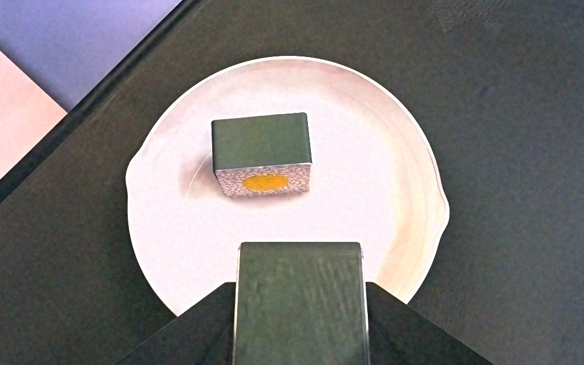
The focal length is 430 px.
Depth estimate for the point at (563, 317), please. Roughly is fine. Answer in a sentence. Looking through the camera, the point at (563, 317) is about 7 inches away.
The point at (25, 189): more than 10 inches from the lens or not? no
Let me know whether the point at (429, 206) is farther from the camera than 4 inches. yes
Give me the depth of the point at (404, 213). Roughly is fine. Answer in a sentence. The point at (404, 213) is at a depth of 7 inches.
